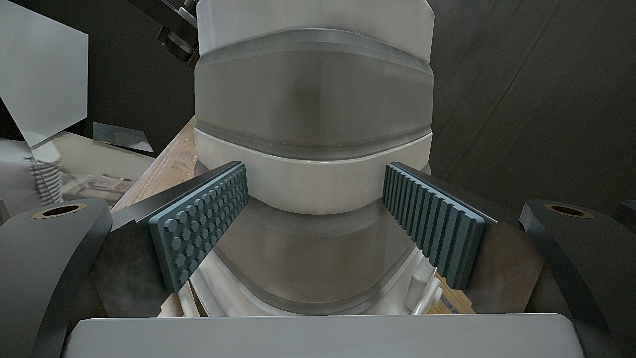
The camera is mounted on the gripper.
**Question:** Is it the point at [59, 200] or the point at [415, 251] that's farther from the camera?
a. the point at [415, 251] b. the point at [59, 200]
**Answer:** b. the point at [59, 200]

**Question:** The point at [196, 276] is how far from the camera?
a. 17 cm b. 36 cm c. 53 cm d. 24 cm
**Answer:** a. 17 cm

**Question:** Between the point at [521, 33] and the point at [271, 23], which is further from where the shot was taken?
a. the point at [521, 33] b. the point at [271, 23]
**Answer:** a. the point at [521, 33]

**Question:** Distance from camera: which is greater, the point at [546, 55] or the point at [312, 102]?
a. the point at [312, 102] b. the point at [546, 55]
**Answer:** b. the point at [546, 55]

**Question:** Estimate, in the real 3D scene, the distance from the point at [59, 200] to the point at [196, 276].
a. 175 cm b. 246 cm c. 488 cm d. 347 cm
**Answer:** a. 175 cm

